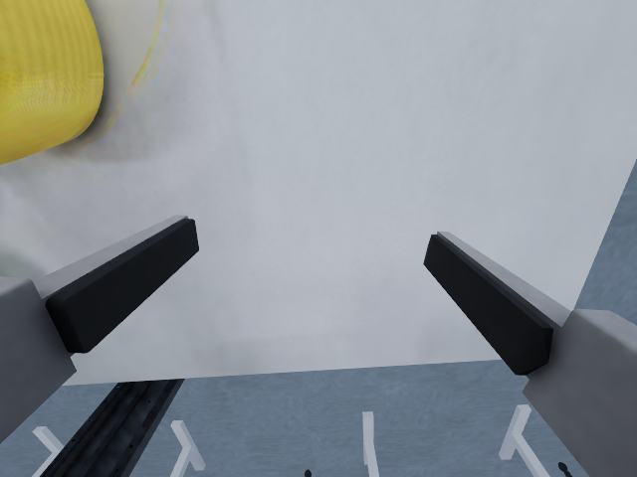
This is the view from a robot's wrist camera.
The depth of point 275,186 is 23.6 centimeters.
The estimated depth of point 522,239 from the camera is 25.7 centimeters.
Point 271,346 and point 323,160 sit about 25.5 centimeters from each other.
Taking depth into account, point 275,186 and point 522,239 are 27.5 centimeters apart.
